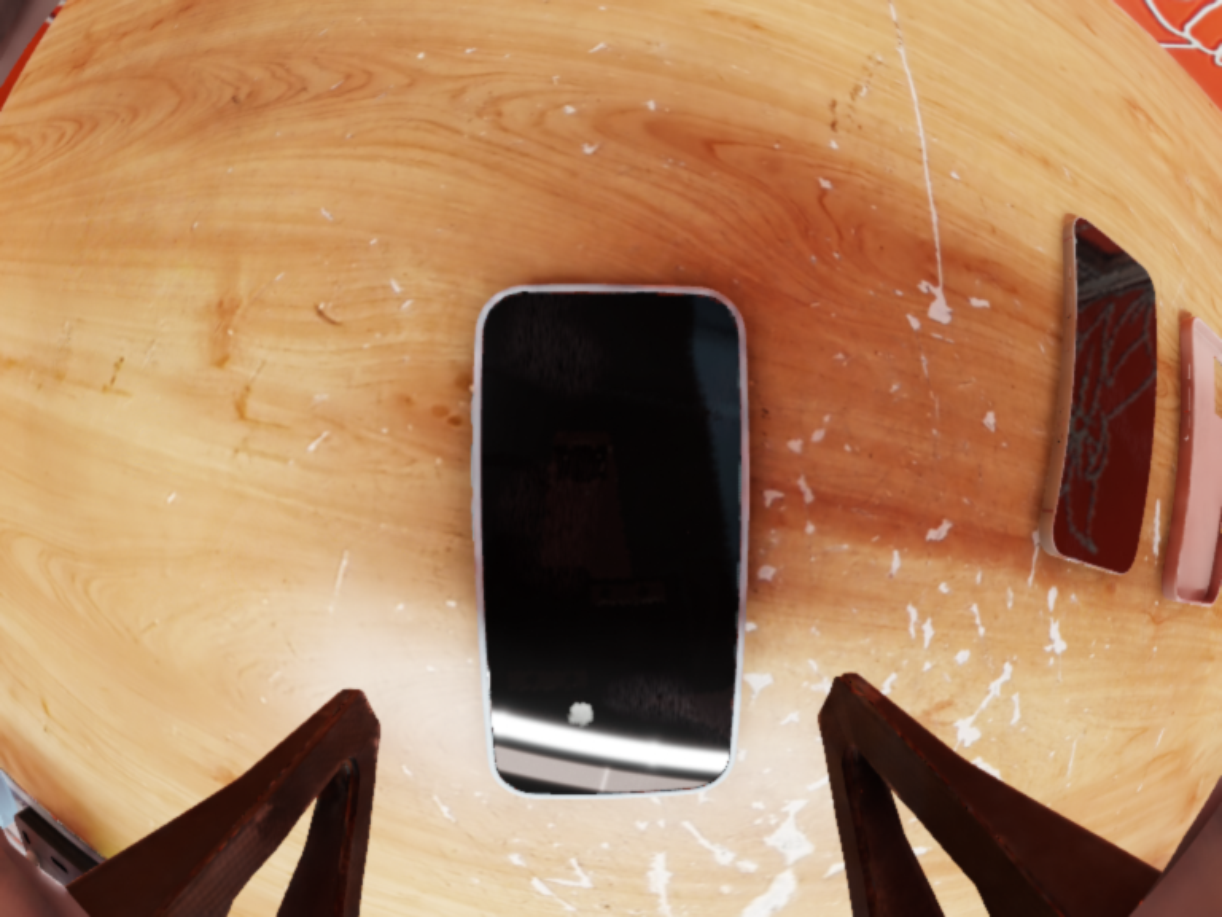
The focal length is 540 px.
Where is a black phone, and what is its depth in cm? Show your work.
Position in the image: (575, 479)
Opposite edges: (482, 542), (739, 542)
Size in the image = 739 − 482 = 257 px
Physical size ≈ 7.0 cm
Depth = focal length × physical size / size in the image = 540 × 7.0 / 257 = 14.7 cm
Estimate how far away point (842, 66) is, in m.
0.159
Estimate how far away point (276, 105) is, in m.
0.148
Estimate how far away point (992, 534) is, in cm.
16.0
